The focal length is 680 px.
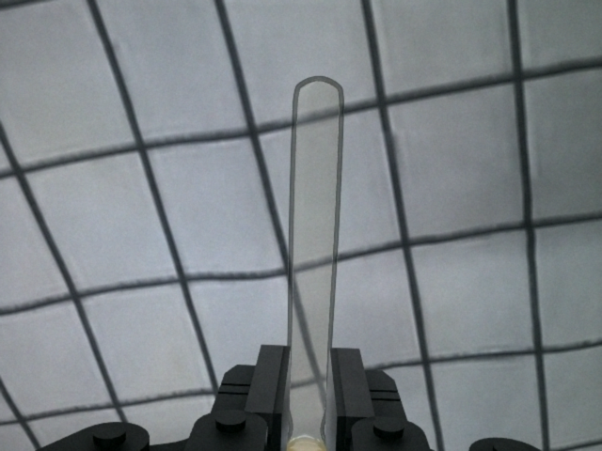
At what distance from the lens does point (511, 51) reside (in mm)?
186

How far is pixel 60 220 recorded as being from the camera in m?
0.22

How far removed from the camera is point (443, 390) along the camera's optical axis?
24.2cm

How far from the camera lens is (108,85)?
0.651ft

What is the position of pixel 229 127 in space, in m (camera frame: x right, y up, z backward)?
(-0.020, 0.028, -0.194)

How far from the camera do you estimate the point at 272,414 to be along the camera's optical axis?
0.12 meters

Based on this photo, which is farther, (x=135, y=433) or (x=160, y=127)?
(x=160, y=127)

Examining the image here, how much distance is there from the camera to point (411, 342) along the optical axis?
9.18 inches

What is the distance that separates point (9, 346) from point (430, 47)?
17.2 centimetres

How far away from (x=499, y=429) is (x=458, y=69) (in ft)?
0.43

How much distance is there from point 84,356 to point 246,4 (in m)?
0.14

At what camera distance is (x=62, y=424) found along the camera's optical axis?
0.26 m

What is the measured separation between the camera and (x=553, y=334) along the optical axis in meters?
0.23

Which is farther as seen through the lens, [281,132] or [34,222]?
[34,222]

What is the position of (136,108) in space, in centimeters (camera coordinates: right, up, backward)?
(-4.8, 3.5, -20.1)

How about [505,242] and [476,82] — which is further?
[505,242]

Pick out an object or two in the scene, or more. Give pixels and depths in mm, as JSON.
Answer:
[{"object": "spoon", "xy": [309, 248], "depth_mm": 141}]

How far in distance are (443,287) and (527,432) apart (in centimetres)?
6.8
